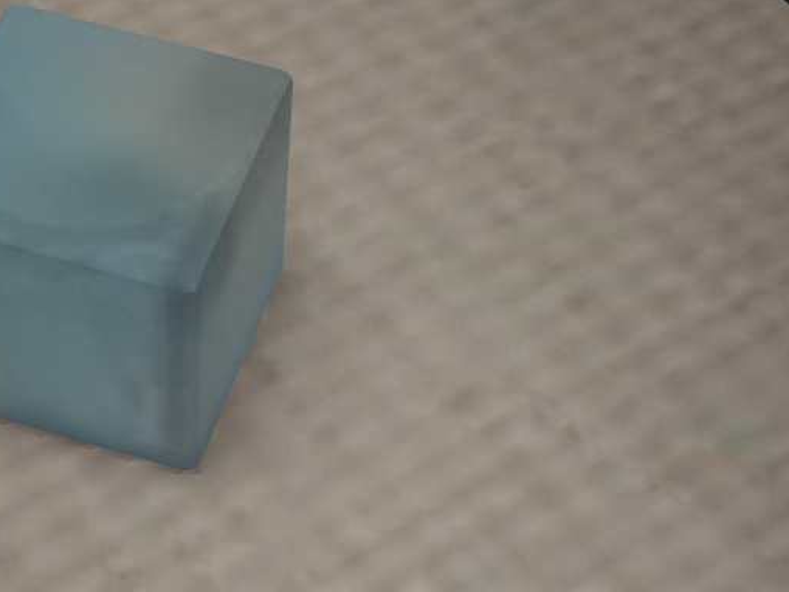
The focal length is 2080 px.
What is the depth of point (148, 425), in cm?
34.2
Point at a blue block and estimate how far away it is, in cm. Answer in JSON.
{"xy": [73, 301], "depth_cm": 32.4}
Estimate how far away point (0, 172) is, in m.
0.33
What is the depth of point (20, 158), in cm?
32.8
